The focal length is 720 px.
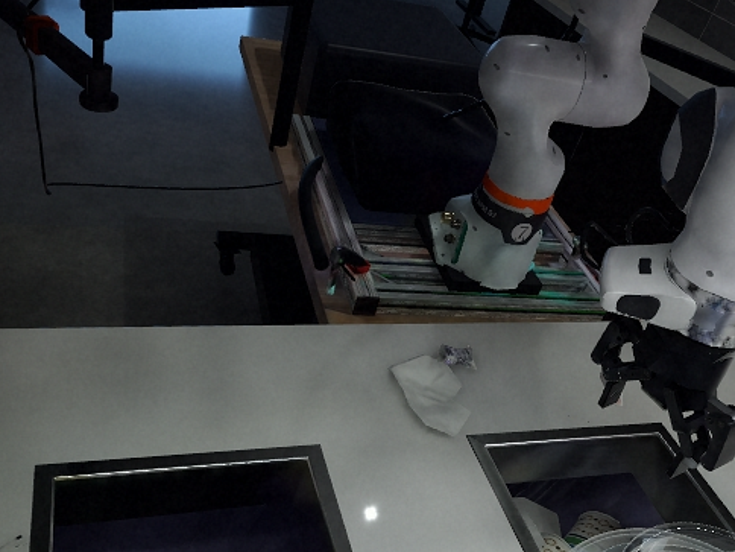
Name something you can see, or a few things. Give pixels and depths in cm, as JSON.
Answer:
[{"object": "white crumpled paper", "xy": [436, 388], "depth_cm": 89.9}]

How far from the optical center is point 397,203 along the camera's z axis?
133.9 cm

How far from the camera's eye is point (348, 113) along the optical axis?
143.8 cm

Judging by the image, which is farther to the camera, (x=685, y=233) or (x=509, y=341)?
(x=509, y=341)

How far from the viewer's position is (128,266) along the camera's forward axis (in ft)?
7.640

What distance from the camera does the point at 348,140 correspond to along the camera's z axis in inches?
55.73

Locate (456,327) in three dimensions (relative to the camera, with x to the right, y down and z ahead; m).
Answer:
(0.124, 0.073, 1.021)

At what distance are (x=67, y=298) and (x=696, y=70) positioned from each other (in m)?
1.743

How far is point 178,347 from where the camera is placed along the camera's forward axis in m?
0.853

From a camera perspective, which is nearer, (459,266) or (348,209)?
(459,266)

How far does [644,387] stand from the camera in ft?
2.217

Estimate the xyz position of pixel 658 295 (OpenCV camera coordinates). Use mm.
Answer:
(224, 16, 569)

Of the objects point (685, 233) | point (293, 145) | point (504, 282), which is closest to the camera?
point (685, 233)

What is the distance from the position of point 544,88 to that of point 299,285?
3.768 ft

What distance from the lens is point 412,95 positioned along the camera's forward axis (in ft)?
5.047

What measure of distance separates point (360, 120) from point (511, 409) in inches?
27.11

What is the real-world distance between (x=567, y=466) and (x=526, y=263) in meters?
0.408

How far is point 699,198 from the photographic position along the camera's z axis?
1.775 ft
